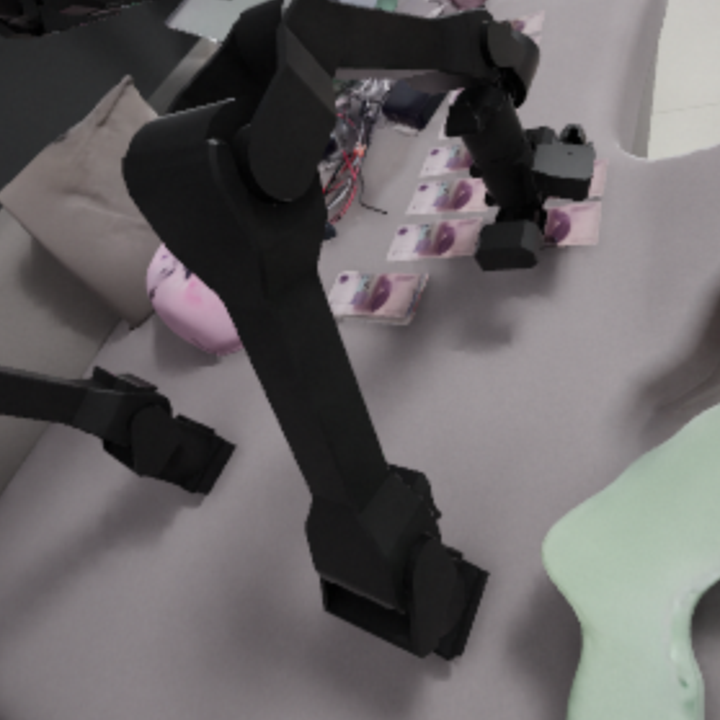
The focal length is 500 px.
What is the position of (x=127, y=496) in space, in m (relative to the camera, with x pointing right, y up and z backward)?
(-0.283, -0.159, -0.760)

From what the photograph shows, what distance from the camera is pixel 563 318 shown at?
49.2 cm

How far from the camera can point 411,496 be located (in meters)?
0.340

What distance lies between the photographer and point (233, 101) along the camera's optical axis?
0.203 metres

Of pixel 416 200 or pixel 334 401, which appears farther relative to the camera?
pixel 416 200

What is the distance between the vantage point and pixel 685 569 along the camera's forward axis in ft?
0.953

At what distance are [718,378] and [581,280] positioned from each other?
0.168m

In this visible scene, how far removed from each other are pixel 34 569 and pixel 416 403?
0.563 m

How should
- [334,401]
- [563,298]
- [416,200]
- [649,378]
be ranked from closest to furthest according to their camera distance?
[334,401] < [649,378] < [563,298] < [416,200]

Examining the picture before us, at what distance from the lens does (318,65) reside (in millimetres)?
236

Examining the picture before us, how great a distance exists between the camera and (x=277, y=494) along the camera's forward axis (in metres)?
0.615

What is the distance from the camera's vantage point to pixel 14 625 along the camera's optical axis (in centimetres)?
76.4

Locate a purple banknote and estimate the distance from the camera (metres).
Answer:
(576, 215), 0.532 metres

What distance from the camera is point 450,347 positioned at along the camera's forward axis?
0.562 meters

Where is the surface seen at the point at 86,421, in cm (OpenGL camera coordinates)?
(-25.1, -4.7, -56.1)

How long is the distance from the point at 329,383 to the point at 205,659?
1.351ft

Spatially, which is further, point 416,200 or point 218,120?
point 416,200

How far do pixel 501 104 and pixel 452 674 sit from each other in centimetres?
46.3
